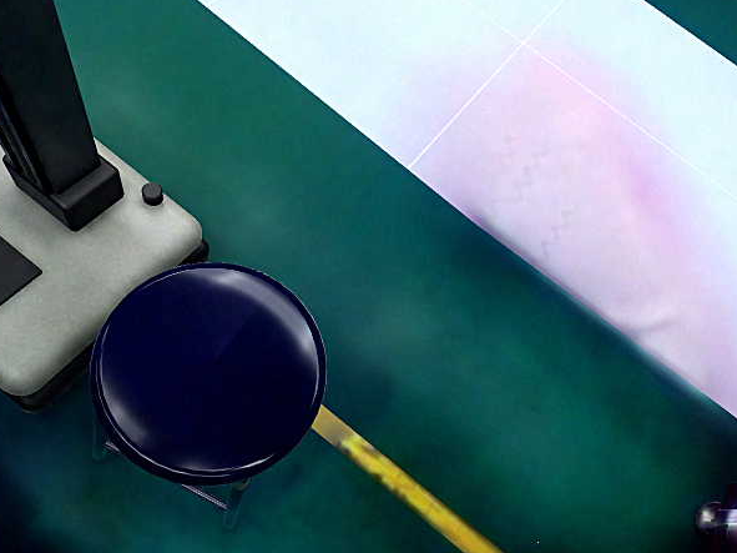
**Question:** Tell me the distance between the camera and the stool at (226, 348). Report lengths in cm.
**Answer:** 67.4 cm

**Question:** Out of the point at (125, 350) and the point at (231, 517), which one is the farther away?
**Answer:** the point at (231, 517)

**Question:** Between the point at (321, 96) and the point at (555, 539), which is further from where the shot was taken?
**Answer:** the point at (321, 96)

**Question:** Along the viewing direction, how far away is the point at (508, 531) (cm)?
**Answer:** 112.5 cm

